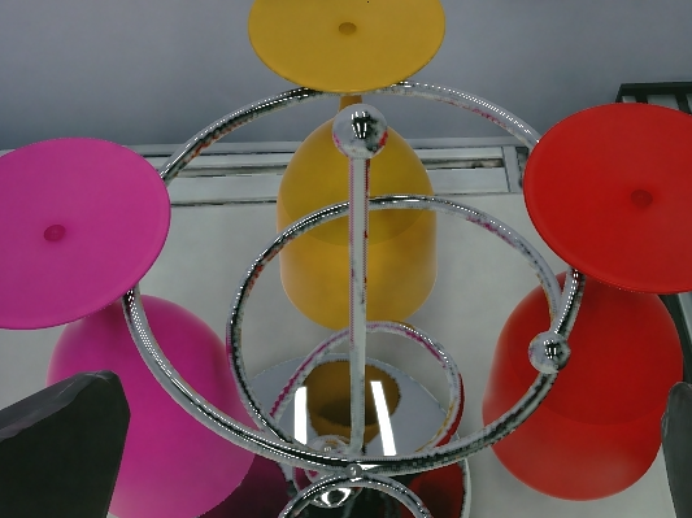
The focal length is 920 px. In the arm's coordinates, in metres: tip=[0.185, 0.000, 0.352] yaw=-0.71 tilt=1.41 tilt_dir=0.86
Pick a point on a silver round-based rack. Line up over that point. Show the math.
Silver round-based rack: pixel (348, 431)
Going straight down, the gripper lands: below the image
Error right in the image ≈ -0.016 m
Error up in the image ≈ 0.122 m
Image right, in the arm's axes = (cos(yaw), sin(yaw)) = (cos(-0.71), sin(-0.71)) = (0.758, -0.652)
Image up, in the arm's axes = (-sin(yaw), cos(yaw)) = (0.652, 0.758)
Move = error right * image right + error up * image up = -0.016 * (0.758, -0.652) + 0.122 * (0.652, 0.758) = (0.067, 0.103) m
Target = tip + move = (0.185, 0.000) + (0.067, 0.103) = (0.252, 0.103) m
Length of the move = sqrt(0.067^2 + 0.103^2) = 0.123 m
Lined up before the move (within 0.02 m)? 0.123 >= 0.02, so no
